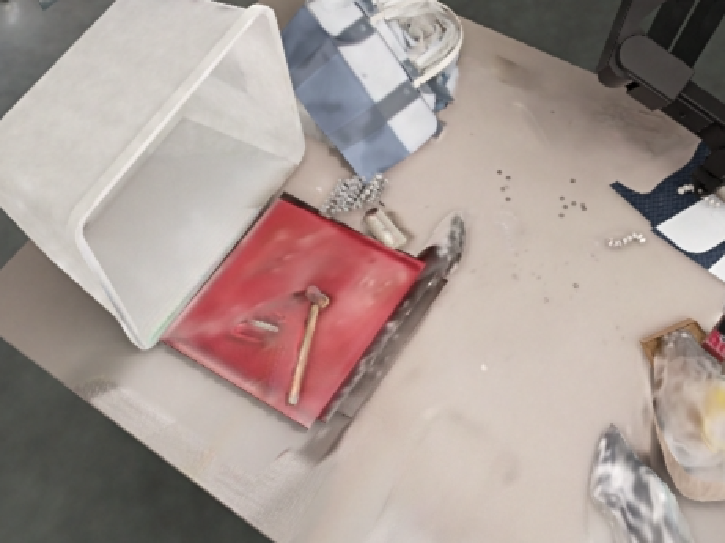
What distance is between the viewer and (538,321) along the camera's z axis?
167.1cm

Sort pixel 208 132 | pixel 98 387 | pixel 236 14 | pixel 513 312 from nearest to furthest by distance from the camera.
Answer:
pixel 236 14 → pixel 98 387 → pixel 513 312 → pixel 208 132

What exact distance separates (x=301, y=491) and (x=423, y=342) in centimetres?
45.0

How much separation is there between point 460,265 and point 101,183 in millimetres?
887

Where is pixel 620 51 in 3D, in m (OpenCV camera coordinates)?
(0.544, -0.468, 1.574)

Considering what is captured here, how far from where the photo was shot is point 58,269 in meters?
1.707

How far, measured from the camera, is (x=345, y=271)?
5.493 feet

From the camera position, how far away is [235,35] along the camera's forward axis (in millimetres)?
1412

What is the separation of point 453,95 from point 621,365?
2.833 ft

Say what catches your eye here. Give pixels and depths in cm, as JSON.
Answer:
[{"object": "red cutting board", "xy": [299, 263], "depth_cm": 168.2}, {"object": "crumpled clear bag", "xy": [658, 539], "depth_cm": 141.1}, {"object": "white plastic tub", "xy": [96, 144], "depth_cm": 131.8}]

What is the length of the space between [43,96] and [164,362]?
64.7 centimetres

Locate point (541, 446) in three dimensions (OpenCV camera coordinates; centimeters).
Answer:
(38.7, 38.2, 153.0)

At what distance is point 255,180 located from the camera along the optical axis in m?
1.830

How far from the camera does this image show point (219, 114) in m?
1.901

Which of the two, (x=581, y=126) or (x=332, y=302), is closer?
(x=332, y=302)

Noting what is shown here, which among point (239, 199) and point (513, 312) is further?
point (239, 199)

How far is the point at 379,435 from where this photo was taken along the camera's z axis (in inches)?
60.22

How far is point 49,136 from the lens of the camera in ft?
4.449
